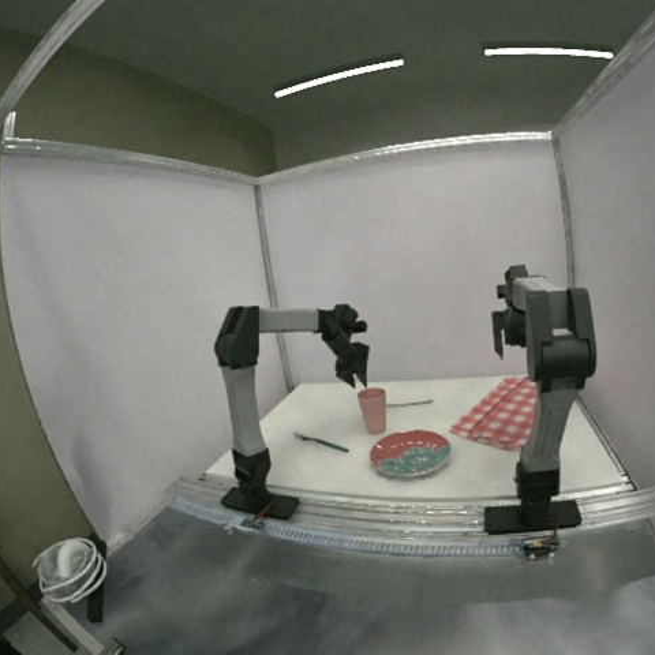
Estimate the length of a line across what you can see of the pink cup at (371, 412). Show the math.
True size ≈ 14.3 cm
Opposite edges: (371, 387), (371, 433)
Size in the image = 433 − 387 = 46 px
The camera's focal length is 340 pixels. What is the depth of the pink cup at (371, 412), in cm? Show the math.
Distance from the camera = focal length × true size ÷ size in the image = 340 × 14.3 ÷ 46 = 105.7 cm
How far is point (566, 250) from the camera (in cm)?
111.7
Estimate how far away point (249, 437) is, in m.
0.682
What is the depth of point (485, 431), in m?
0.915
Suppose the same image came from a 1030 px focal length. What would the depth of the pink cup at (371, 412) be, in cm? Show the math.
Distance from the camera = focal length × true size ÷ size in the image = 1030 × 14.3 ÷ 46 = 320.2 cm
